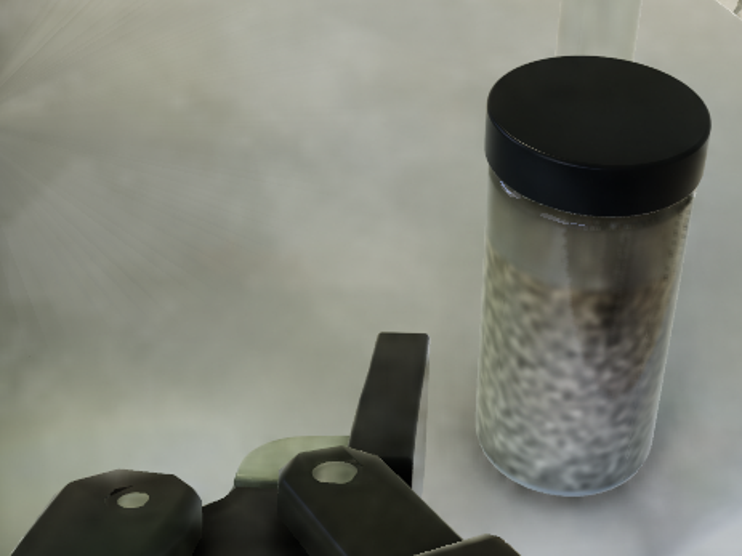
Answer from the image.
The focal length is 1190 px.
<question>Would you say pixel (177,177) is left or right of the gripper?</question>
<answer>Left.</answer>
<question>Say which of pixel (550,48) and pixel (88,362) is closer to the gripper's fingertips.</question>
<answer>Pixel (88,362).</answer>
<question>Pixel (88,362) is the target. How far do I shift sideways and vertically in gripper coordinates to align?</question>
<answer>Left: 12.7 cm, down: 4.8 cm.</answer>
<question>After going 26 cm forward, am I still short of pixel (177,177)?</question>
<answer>No.</answer>
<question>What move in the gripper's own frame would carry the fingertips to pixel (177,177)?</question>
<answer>Left: 12.3 cm, down: 2.2 cm, forward: 19.8 cm.</answer>
